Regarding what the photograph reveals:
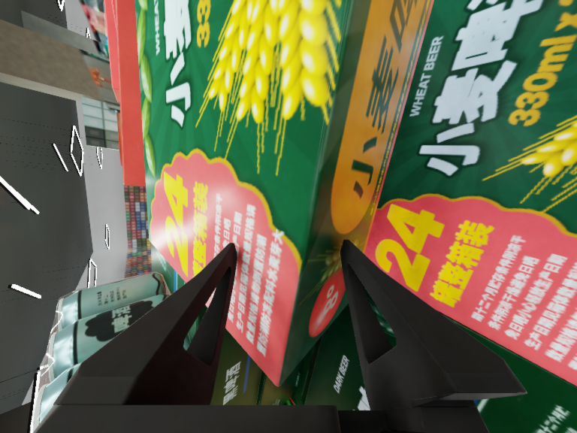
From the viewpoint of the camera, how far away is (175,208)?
7.31 inches

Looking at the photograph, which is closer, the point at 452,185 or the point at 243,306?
the point at 243,306

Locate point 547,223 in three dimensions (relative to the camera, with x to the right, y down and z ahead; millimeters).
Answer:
(229, 6, 156)

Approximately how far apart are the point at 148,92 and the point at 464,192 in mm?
370

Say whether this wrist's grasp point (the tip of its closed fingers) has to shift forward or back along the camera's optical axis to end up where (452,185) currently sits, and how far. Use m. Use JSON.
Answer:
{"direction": "forward", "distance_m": 0.081}

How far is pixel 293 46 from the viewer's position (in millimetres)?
78

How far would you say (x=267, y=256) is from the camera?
104mm

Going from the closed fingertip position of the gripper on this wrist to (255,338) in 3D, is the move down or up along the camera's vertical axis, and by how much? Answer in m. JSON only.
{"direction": "down", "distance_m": 0.062}

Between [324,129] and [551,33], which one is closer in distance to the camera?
[324,129]

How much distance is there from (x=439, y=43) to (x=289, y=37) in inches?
9.65

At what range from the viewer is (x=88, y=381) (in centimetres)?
4.5

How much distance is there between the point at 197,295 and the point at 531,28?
0.33 metres

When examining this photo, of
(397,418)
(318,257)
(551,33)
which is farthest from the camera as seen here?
(551,33)

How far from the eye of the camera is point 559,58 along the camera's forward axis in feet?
0.48

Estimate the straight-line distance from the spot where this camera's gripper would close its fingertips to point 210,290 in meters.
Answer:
0.05

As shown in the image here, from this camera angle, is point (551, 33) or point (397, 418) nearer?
point (397, 418)

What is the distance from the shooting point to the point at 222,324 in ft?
0.33

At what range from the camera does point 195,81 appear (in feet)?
0.43

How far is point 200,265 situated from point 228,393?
0.27 m

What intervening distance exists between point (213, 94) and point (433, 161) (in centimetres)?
24.5

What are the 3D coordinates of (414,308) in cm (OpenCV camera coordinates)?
(4.5, 3.3, 6.2)

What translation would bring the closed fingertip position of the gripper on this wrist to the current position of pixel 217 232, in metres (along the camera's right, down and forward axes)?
(-0.055, -0.008, 0.017)

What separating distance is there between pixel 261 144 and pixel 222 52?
0.07 m

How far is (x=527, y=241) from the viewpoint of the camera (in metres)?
0.16

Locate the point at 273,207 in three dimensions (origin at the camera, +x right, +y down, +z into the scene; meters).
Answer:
(-0.008, -0.005, 0.096)

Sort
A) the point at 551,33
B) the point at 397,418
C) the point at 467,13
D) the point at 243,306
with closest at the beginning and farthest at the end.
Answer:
the point at 397,418 → the point at 243,306 → the point at 551,33 → the point at 467,13

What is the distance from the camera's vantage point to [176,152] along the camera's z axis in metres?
0.17
